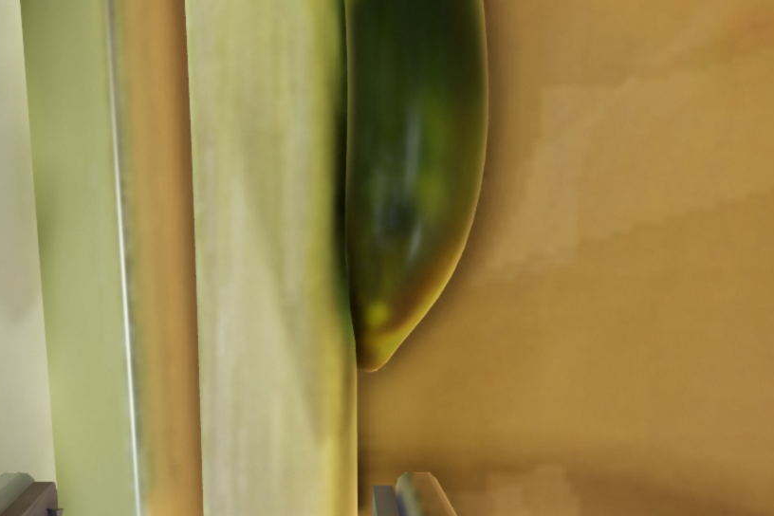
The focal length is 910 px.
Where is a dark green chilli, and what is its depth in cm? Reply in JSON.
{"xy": [402, 34], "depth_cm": 10.0}
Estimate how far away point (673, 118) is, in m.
0.102
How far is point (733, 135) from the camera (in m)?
0.099
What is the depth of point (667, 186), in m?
0.103
